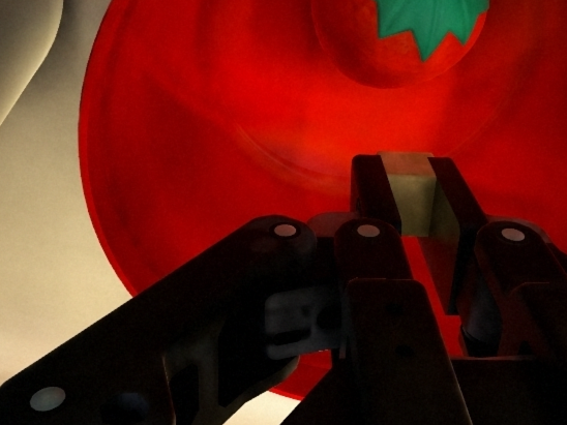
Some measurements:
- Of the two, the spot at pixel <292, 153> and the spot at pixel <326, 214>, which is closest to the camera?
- The spot at pixel <326, 214>.
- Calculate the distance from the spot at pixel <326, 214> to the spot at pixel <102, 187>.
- 5cm.
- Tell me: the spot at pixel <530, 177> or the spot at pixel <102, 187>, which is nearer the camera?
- The spot at pixel <102, 187>.
